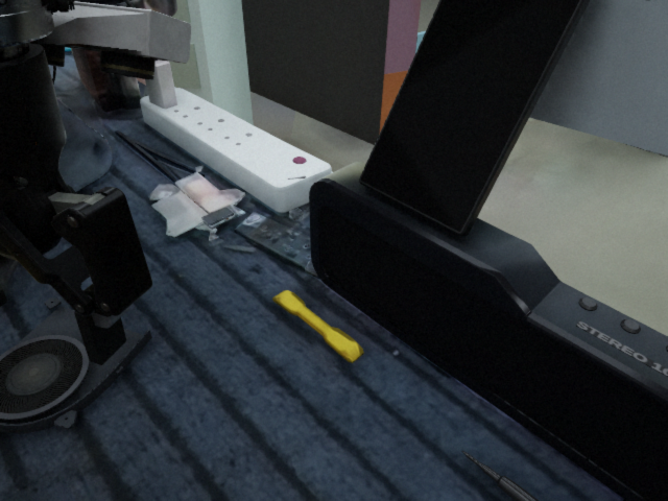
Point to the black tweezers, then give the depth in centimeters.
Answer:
(143, 152), 52.4 centimeters

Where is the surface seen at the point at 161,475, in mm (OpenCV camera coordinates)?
(-93, 121, 266)

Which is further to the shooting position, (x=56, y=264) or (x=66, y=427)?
(x=66, y=427)

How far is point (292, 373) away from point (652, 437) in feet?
0.642

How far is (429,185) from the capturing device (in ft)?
0.916

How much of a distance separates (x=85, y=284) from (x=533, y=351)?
319 millimetres

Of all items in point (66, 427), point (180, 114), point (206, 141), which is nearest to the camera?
point (66, 427)

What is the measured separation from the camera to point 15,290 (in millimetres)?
373

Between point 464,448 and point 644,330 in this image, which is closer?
point 644,330

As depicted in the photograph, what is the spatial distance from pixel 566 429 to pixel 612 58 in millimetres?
199

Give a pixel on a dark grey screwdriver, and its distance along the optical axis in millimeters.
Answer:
[506,482], 254 millimeters

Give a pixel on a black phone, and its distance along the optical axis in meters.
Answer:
(423, 149), 0.283 meters

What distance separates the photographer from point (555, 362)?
0.251 m

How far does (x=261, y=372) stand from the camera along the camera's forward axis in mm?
319

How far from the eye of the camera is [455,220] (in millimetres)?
269

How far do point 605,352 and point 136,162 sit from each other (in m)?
0.466

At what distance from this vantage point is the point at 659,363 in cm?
22.8

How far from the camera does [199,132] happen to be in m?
0.507

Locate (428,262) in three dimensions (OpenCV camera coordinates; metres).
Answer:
(0.054, 0.007, 0.284)

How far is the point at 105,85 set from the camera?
59.7 centimetres

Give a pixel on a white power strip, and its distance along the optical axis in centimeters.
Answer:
(280, 179), 43.9 centimeters
